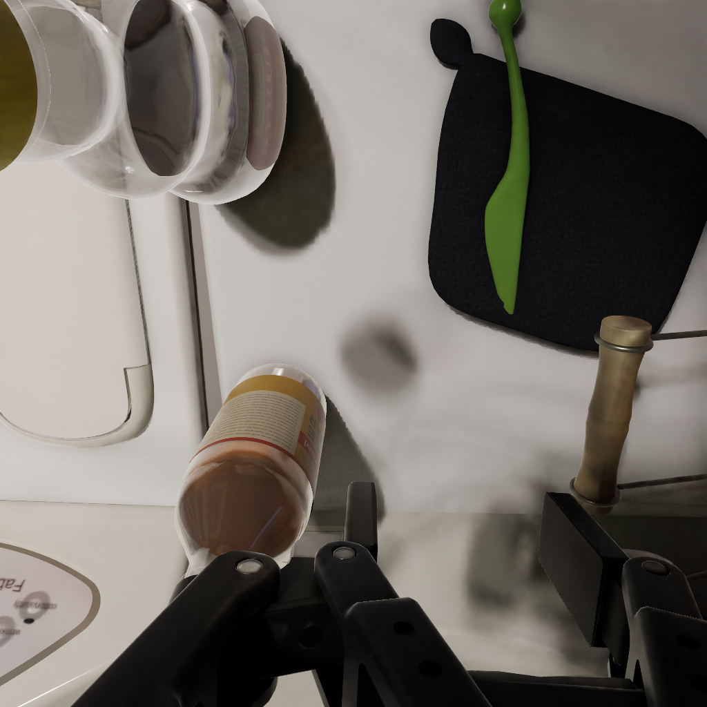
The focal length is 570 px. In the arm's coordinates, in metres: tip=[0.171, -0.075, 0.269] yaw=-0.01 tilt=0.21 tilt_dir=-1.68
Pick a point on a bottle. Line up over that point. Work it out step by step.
Bottle: at (252, 478)
Going straight down, the gripper lands at: (414, 299)
Offset right in the picture ≈ -0.077 m
Offset up in the picture ≈ -0.050 m
Picture right, in the arm's axes = (cos(yaw), sin(yaw)) = (cos(-0.01), sin(-0.01)) = (1.000, -0.010)
Picture up, in the arm's axes = (-sin(yaw), cos(yaw)) = (0.010, 1.000)
Move = offset right × picture right + offset up × picture up = -0.077 × (1.000, -0.010) + (-0.050) × (0.010, 1.000) = (-0.077, -0.049) m
Target = tip + move = (0.171, -0.075) + (-0.077, -0.049) = (0.094, -0.124) m
Length of the move = √((-0.077)² + (-0.049)²) = 0.091 m
Lined up already (within 0.02 m)? 0.091 ≥ 0.02, so no
